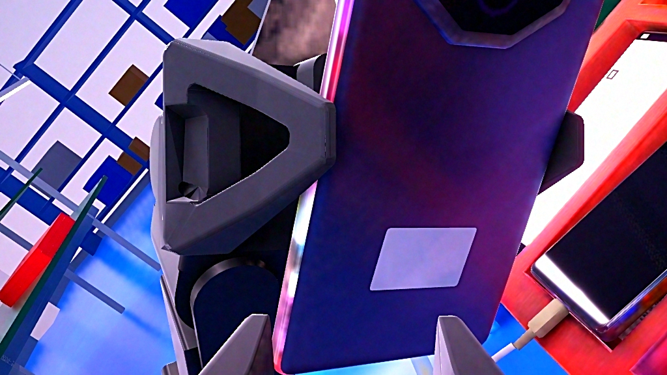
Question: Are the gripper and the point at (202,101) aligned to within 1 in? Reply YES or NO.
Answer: NO

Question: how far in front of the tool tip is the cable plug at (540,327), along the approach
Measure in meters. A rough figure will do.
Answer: 0.18 m along the approach axis.

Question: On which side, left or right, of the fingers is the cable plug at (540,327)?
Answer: right

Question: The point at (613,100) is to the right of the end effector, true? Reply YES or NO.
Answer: YES

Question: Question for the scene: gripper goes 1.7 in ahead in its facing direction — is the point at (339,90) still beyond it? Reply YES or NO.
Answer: YES

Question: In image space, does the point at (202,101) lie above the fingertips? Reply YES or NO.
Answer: YES.

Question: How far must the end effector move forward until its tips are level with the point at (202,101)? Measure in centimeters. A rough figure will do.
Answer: Still 12 cm.

